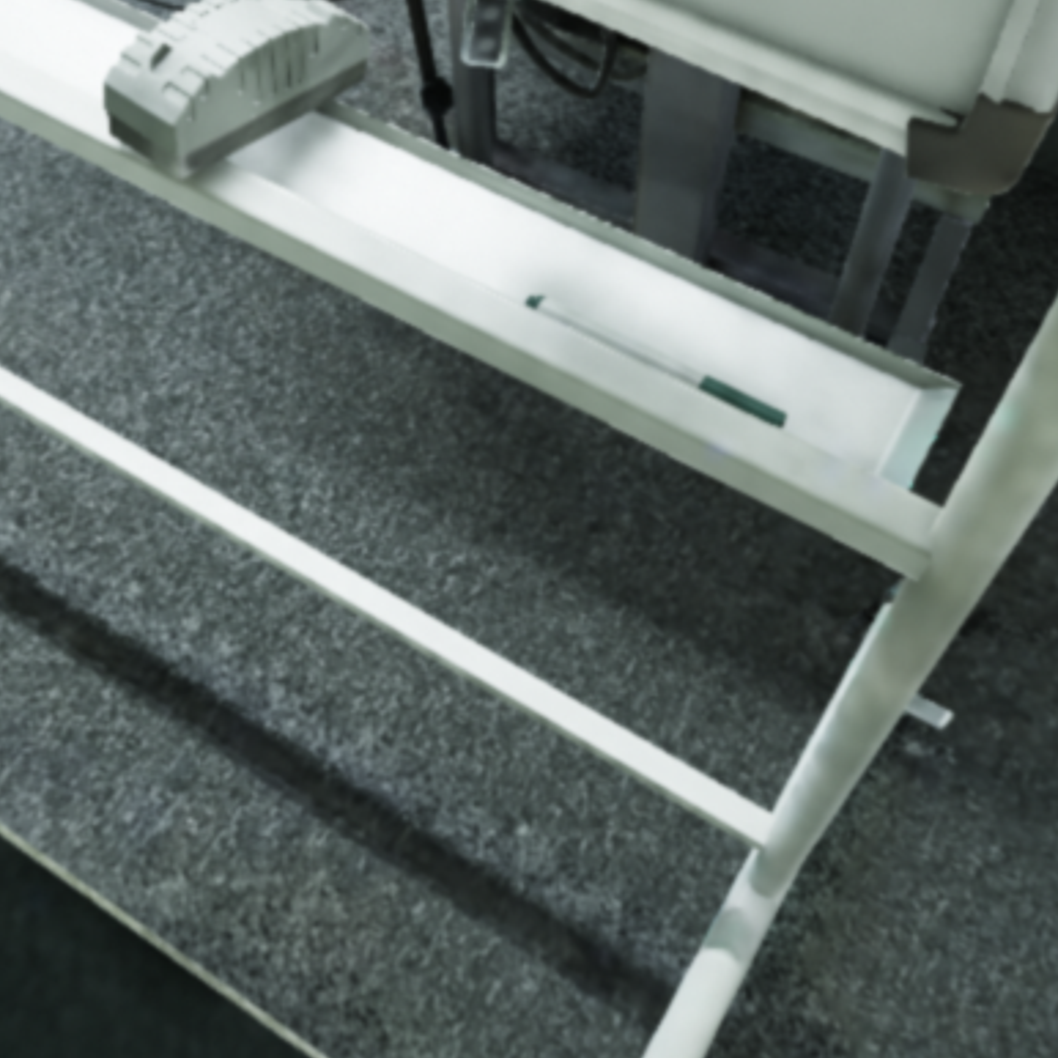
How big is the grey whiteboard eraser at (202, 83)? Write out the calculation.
True size ~ 13.4 cm
Edge pixels: (110, 134), (339, 10)
Size in pixels = sqrt((339 - 110)**2 + (134 - 10)**2) = 260 px
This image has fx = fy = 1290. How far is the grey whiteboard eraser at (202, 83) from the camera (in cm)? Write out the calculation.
Depth = focal length * true size / size in pixels = 1290 * 13.4 / 260 = 66.5 cm
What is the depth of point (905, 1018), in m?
1.062
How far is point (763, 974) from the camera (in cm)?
108.0
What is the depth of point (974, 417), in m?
1.390
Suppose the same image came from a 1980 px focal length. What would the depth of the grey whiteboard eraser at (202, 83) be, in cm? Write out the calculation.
Depth = focal length * true size / size in pixels = 1980 * 13.4 / 260 = 102.0 cm
